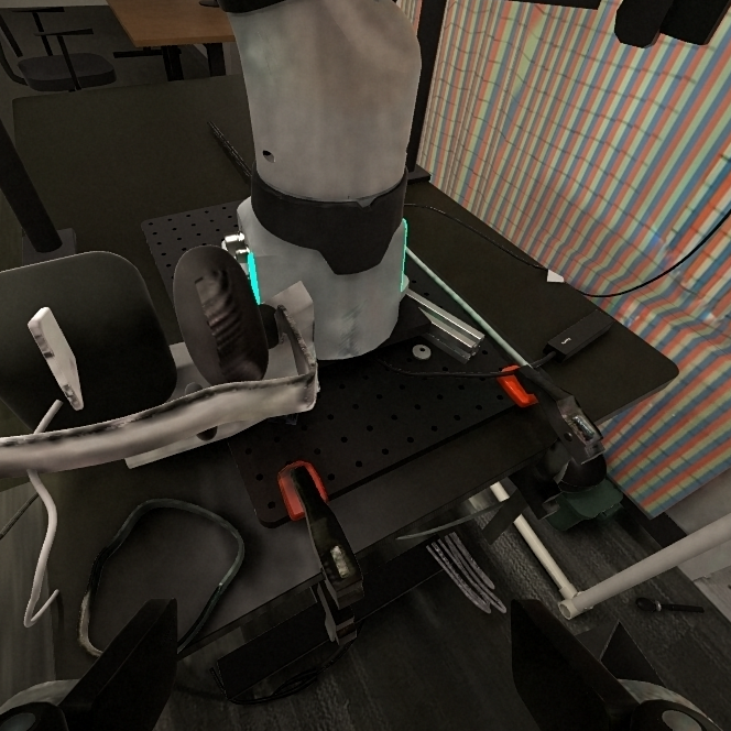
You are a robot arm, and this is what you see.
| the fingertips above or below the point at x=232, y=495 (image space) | below |
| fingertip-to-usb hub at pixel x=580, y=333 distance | 43.5 cm |
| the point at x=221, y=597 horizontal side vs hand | left |
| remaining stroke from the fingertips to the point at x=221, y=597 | 17.5 cm |
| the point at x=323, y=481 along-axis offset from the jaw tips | 21.6 cm |
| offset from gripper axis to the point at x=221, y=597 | left by 7.9 cm, down by 8.3 cm |
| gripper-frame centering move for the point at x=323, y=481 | left by 1.1 cm, down by 1.5 cm |
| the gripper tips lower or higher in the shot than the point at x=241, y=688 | higher |
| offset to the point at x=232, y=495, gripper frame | left by 8.3 cm, down by 2.7 cm, forward by 21.9 cm |
